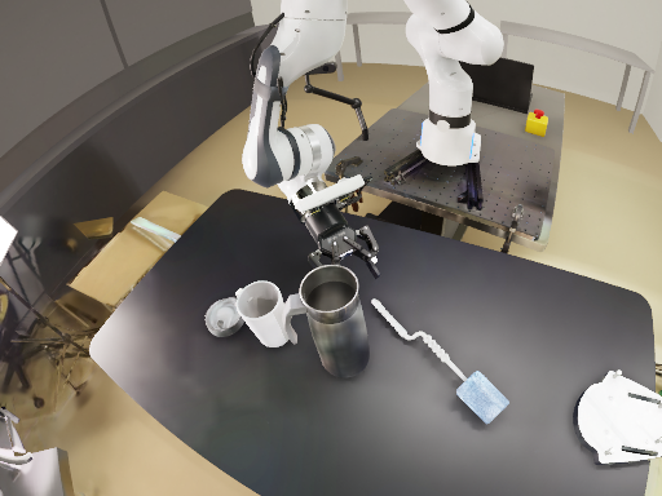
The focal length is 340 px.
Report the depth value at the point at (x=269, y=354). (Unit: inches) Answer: From the lens, the point at (x=269, y=354) is about 26.0 inches away.
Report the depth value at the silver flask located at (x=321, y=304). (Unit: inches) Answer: From the lens, the silver flask located at (x=321, y=304) is about 22.2 inches away.
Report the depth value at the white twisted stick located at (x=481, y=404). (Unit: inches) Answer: From the lens, the white twisted stick located at (x=481, y=404) is about 19.1 inches away.
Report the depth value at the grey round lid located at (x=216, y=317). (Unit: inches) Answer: From the lens, the grey round lid located at (x=216, y=317) is about 28.7 inches away.
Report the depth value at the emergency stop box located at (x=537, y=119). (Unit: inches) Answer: From the lens, the emergency stop box located at (x=537, y=119) is about 40.5 inches away.
